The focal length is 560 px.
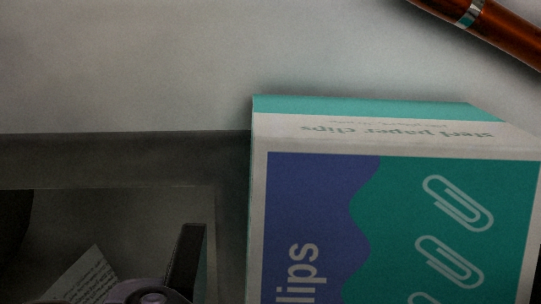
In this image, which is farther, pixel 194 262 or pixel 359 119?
pixel 359 119

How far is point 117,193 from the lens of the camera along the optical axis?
357 mm

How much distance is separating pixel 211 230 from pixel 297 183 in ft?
0.78

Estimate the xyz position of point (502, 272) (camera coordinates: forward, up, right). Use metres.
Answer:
(0.138, -0.030, 0.057)

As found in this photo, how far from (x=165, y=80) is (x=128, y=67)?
0.041 ft

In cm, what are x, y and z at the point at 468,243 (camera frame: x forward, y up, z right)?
(13.6, -2.2, 4.8)

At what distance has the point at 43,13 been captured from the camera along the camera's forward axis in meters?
0.17

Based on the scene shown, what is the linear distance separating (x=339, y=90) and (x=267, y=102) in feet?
0.10

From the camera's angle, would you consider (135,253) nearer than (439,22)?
No

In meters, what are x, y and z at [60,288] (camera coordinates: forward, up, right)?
(0.348, -0.084, -0.130)

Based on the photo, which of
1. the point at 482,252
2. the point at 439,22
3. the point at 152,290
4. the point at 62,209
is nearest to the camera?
the point at 152,290

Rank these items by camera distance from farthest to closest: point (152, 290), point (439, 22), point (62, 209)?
point (62, 209) > point (439, 22) > point (152, 290)

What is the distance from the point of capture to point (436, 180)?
0.13 metres

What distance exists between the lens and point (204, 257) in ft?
0.49

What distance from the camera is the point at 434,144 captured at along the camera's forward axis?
129mm

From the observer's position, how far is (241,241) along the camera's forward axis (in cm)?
19.7

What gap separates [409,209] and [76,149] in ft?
0.37

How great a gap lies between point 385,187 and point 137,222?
0.848 feet

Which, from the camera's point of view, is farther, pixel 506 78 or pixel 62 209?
pixel 62 209

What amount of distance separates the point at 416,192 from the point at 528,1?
0.09 m

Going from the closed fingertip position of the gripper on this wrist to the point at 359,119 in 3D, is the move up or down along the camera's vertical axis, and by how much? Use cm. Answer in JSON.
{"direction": "up", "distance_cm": 3.6}

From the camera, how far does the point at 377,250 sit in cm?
13.5

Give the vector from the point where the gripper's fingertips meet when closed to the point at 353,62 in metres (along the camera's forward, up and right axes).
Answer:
(0.011, 0.056, 0.002)

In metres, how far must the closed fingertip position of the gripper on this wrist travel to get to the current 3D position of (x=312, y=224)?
0.04

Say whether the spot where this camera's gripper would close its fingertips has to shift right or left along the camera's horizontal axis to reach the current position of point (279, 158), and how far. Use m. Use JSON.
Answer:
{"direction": "left", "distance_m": 0.023}

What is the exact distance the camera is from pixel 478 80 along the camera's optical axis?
0.18 metres

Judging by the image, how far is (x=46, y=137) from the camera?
185mm
